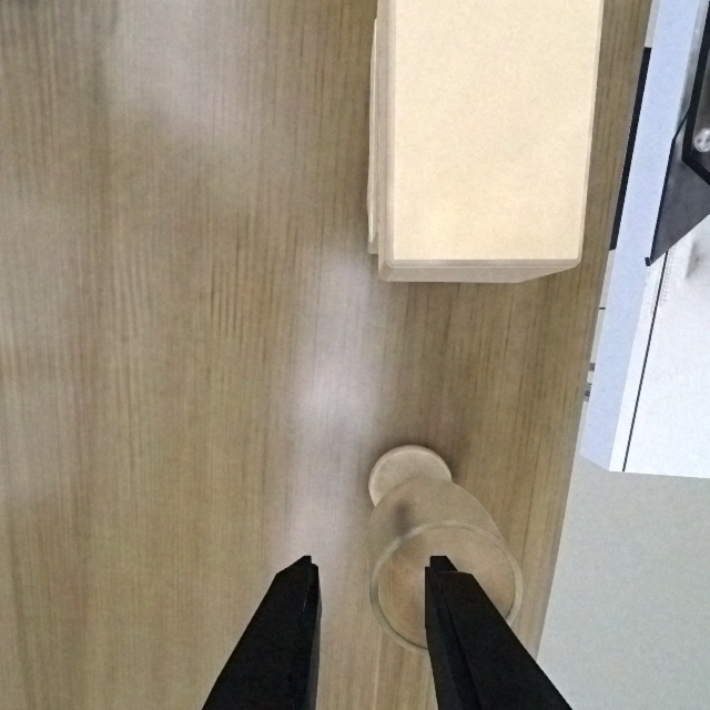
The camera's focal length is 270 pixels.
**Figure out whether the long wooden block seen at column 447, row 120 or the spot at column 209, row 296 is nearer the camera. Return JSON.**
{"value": "long wooden block seen at column 447, row 120"}

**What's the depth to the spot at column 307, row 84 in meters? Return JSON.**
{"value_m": 0.119}

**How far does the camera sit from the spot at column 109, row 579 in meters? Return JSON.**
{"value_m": 0.146}

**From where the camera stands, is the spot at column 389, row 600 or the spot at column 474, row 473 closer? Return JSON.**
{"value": "spot at column 389, row 600"}

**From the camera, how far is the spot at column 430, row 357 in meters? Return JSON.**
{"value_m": 0.132}

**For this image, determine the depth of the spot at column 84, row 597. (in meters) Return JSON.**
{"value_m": 0.147}

